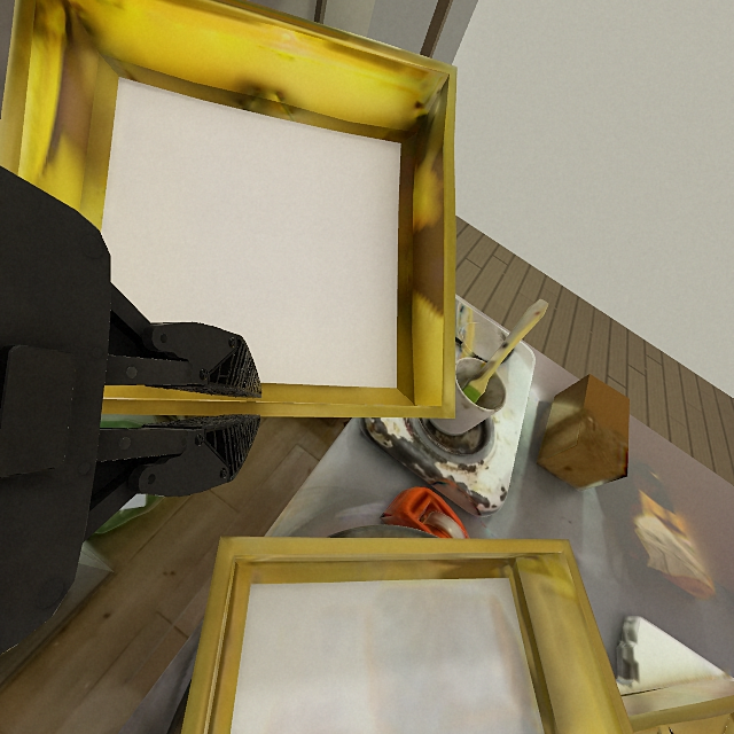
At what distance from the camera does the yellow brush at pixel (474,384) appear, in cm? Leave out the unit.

44.7

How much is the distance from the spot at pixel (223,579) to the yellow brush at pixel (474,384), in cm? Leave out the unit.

35.8

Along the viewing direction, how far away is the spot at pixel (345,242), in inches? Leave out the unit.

10.9

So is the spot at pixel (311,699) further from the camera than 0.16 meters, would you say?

Yes.

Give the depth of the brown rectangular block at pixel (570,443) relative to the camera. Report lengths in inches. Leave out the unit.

19.0

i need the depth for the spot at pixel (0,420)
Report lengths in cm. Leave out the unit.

5.2

